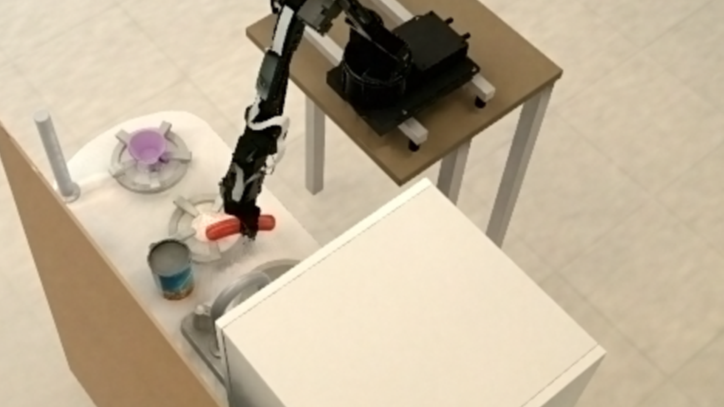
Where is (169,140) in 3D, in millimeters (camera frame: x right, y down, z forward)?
(-324, -107, 1663)

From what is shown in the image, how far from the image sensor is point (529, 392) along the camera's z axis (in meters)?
1.050

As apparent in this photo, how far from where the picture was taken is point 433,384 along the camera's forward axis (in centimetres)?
104.9

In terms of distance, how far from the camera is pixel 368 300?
3.608 feet

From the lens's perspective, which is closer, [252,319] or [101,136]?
[252,319]

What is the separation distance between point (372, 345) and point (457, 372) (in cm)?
9.4

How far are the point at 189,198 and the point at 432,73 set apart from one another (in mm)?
434

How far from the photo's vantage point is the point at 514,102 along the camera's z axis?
161.9 cm

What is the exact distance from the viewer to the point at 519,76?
1649 millimetres

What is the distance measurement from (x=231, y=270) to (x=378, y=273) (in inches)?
18.61

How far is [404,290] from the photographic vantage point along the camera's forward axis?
1.109m

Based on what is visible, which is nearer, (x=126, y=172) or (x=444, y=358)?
(x=444, y=358)

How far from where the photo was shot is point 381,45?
1.402 m

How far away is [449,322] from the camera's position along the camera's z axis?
109.0 centimetres

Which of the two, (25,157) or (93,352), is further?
(93,352)

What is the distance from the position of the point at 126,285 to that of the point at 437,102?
0.652 m

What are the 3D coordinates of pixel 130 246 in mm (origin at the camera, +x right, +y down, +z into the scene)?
(-364, 68, 1550)
